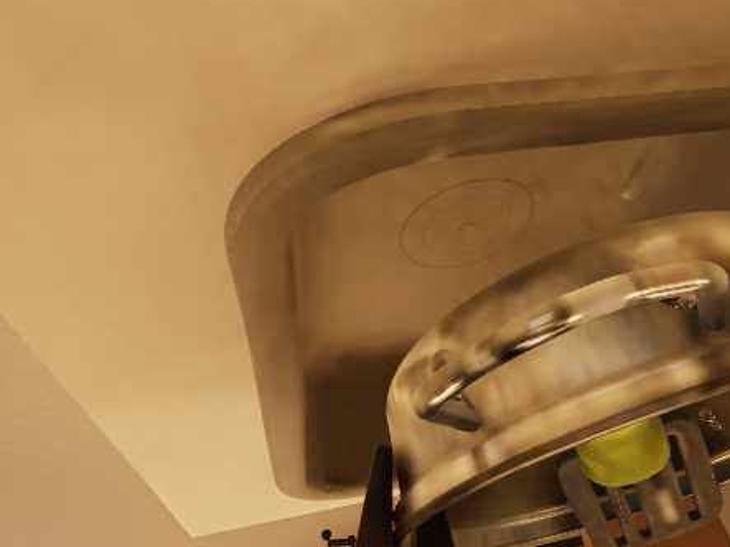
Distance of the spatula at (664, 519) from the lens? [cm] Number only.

14

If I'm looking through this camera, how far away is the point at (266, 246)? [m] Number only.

0.12

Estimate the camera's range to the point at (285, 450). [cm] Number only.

22

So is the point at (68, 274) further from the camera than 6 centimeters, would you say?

Yes

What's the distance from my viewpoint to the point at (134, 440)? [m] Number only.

0.20

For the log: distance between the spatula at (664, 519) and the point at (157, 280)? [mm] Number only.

133

